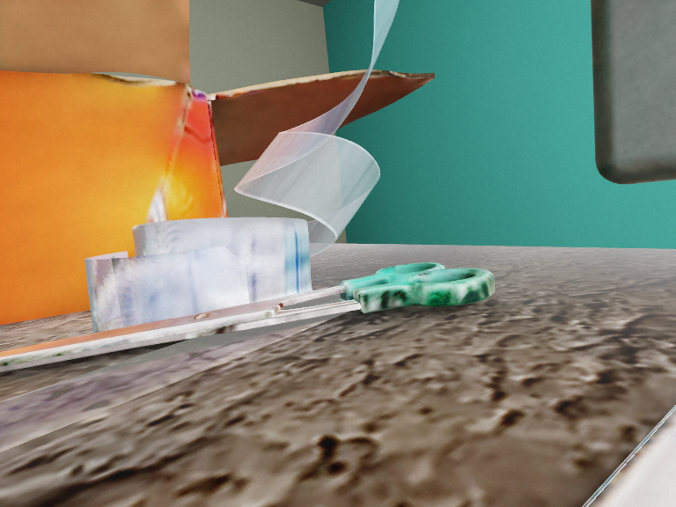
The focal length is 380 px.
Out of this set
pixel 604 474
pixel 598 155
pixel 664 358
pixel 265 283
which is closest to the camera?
pixel 604 474

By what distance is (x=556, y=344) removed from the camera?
82mm

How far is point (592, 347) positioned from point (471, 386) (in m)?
0.03

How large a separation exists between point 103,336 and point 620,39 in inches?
14.71

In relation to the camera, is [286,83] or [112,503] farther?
[286,83]

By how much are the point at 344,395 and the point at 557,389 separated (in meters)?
0.04

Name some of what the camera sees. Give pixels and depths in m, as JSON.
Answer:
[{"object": "green handled scissors", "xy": [378, 292], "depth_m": 0.115}]

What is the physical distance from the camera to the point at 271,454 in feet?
0.18

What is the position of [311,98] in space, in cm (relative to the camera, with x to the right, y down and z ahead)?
(-1.8, -10.2, 24.7)

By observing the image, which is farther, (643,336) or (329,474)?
(643,336)

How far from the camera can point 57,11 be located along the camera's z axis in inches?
5.36

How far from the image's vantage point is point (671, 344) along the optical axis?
0.08m

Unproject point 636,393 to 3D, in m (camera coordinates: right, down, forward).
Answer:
(0.048, 0.022, 0.060)

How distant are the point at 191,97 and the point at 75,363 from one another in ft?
0.43

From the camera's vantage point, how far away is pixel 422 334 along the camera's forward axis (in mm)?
97

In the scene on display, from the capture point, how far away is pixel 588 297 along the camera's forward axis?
4.50 inches

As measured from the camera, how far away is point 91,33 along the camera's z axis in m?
0.15

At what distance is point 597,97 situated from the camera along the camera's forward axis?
30.2 cm
